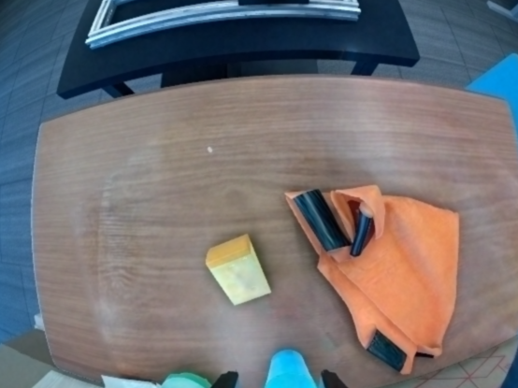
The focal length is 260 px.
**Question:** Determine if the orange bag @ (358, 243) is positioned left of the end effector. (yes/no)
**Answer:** no

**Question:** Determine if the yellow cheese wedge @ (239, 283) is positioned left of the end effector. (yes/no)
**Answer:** yes

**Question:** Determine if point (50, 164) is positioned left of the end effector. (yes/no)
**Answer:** yes

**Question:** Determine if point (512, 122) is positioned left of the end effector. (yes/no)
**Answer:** no

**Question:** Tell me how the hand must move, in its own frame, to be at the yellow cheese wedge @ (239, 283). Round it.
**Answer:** left by 0.03 meters, then up by 0.06 meters, then forward by 0.06 meters

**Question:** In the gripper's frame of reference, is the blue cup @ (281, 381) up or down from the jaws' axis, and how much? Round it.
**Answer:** down by 0.04 meters

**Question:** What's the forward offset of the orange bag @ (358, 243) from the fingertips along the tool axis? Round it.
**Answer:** 0.04 meters

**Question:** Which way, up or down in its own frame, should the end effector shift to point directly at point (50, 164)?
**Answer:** up

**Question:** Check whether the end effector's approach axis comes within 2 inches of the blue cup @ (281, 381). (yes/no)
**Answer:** yes

